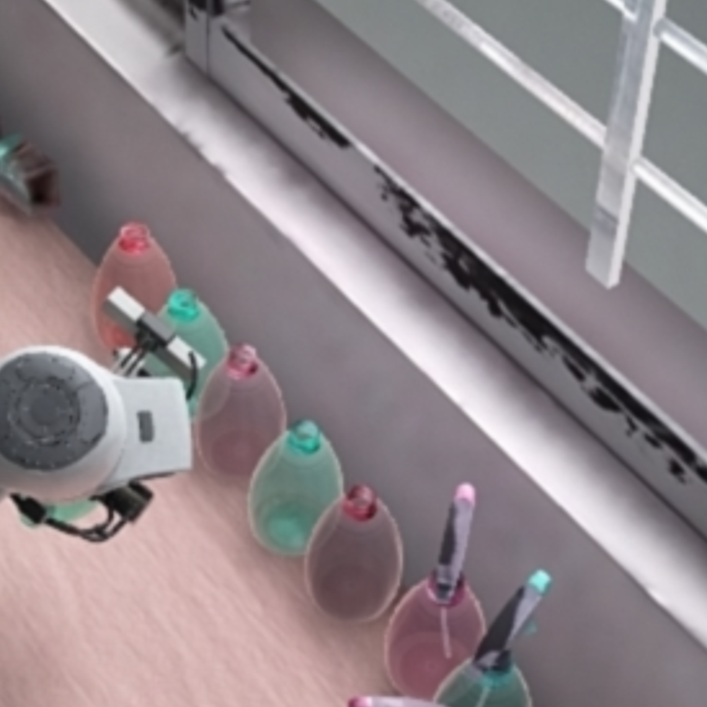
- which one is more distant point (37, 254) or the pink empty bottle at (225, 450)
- point (37, 254)
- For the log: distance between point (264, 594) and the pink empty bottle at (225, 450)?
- 0.13 m
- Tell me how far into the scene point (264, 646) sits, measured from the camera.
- 1.34 m
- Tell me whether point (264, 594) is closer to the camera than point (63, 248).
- yes
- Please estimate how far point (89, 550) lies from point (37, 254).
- 0.38 m
